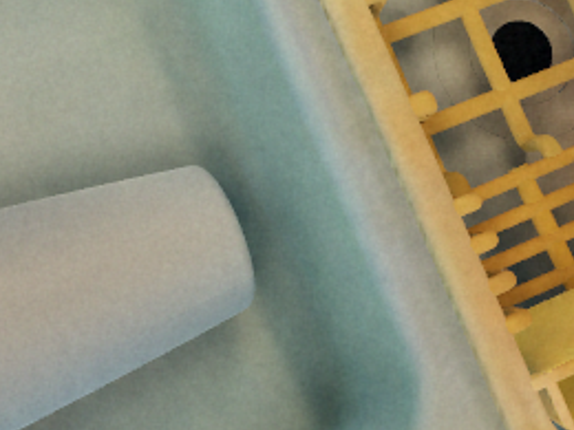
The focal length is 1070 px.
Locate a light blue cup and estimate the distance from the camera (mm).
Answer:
(129, 245), 222 mm

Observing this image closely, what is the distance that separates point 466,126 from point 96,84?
0.095 m

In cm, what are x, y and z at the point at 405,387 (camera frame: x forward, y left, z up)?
(21.8, -2.4, -3.5)

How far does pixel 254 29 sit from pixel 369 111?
1.26 inches

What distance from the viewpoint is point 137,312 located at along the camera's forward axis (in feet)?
0.729

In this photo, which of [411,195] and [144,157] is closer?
[411,195]

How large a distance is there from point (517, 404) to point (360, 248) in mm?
43

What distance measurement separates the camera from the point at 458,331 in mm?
212

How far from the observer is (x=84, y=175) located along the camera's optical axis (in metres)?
0.263

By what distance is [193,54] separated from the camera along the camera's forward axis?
26.5 cm

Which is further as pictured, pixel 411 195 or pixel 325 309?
pixel 325 309

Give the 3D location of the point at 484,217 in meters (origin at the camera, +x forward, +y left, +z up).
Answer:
(0.271, -0.050, -0.001)

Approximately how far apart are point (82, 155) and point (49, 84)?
0.064 ft

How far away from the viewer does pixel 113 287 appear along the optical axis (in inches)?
8.64

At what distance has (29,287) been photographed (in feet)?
0.701

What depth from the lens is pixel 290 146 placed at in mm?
231

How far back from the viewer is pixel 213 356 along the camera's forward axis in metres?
0.262
